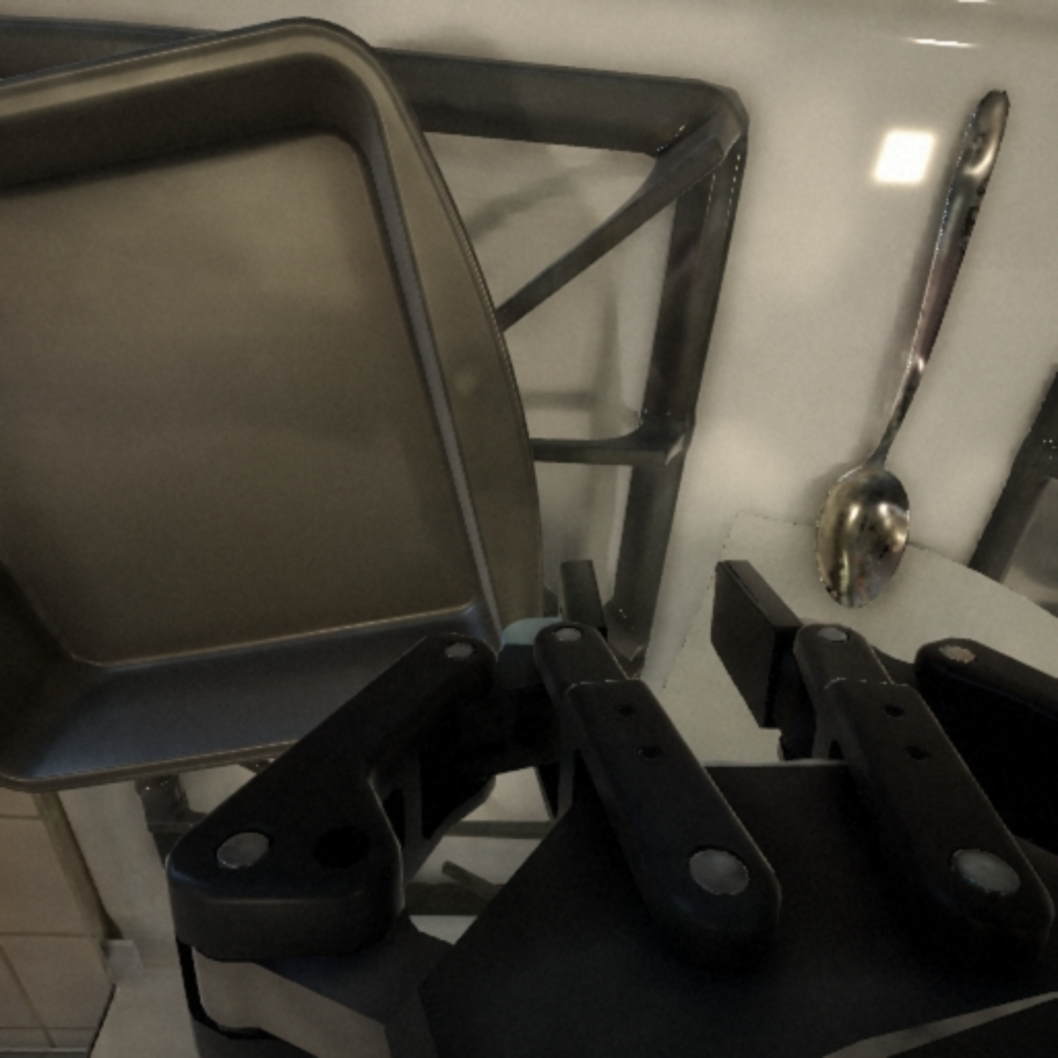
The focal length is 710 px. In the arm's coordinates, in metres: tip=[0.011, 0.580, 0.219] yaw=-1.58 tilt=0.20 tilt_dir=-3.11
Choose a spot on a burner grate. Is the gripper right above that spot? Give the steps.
Burner grate: at (645, 114)
Spot straight below the gripper: (589, 377)
Offset right in the image: about 0.008 m
Offset up in the image: about 0.099 m
Image right, in the arm's axes = (cos(yaw), sin(yaw)) = (cos(-1.58), sin(-1.58)) = (-0.009, -1.000)
Image up, in the arm's axes = (-sin(yaw), cos(yaw)) = (1.000, -0.009)
Move = offset right * image right + offset up * image up = 0.008 * (-0.009, -1.000) + 0.099 * (1.000, -0.009) = (0.099, -0.009) m
Goal = tip + move = (0.011, 0.580) + (0.099, -0.009) = (0.110, 0.571) m
Length of the move = sqrt(0.099^2 + (-0.009)^2) = 0.099 m
Lined up (within 0.02 m)? 0.099 >= 0.02, so no
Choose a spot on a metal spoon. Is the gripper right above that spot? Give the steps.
Metal spoon: at (860, 552)
Spot straight below the gripper: (589, 377)
Offset right in the image: about 0.121 m
Offset up in the image: about -0.066 m
Image right, in the arm's axes = (cos(yaw), sin(yaw)) = (cos(-1.58), sin(-1.58)) = (-0.009, -1.000)
Image up, in the arm's axes = (-sin(yaw), cos(yaw)) = (1.000, -0.009)
Move = offset right * image right + offset up * image up = 0.121 * (-0.009, -1.000) + (-0.066) * (1.000, -0.009) = (-0.067, -0.120) m
Goal = tip + move = (0.011, 0.580) + (-0.067, -0.120) = (-0.056, 0.460) m
Length of the move = sqrt((-0.067)^2 + (-0.120)^2) = 0.137 m
Lined up (within 0.02 m)? 0.137 >= 0.02, so no
